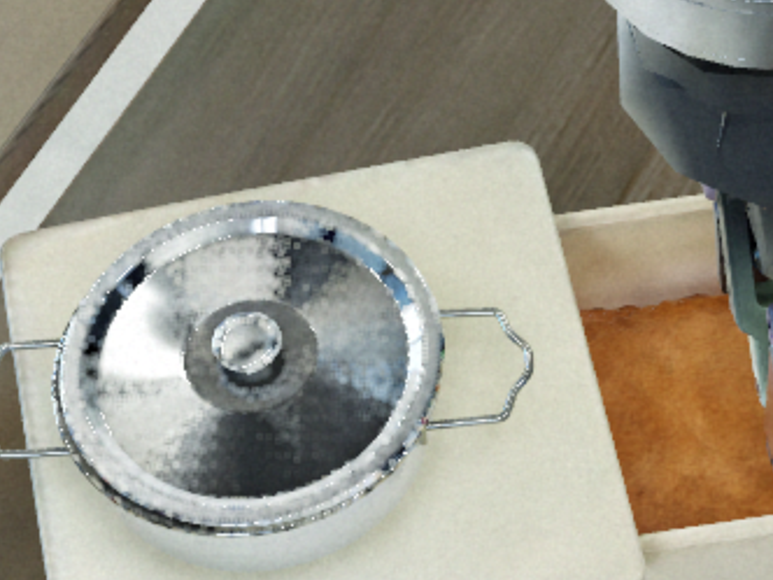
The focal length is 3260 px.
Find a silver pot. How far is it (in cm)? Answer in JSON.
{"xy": [254, 553], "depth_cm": 82.1}
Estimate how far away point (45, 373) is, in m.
0.868
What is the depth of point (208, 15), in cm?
107.8
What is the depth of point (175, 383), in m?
0.827
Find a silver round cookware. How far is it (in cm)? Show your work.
Position in the image: (171, 371)
Edges: (60, 363), (444, 363)
Span in the image = 444 - 60 = 384 px
Physical span ≈ 9.8 cm
Depth = focal length × physical span / span in the image = 3260 × 9.8 / 384 = 83.2 cm
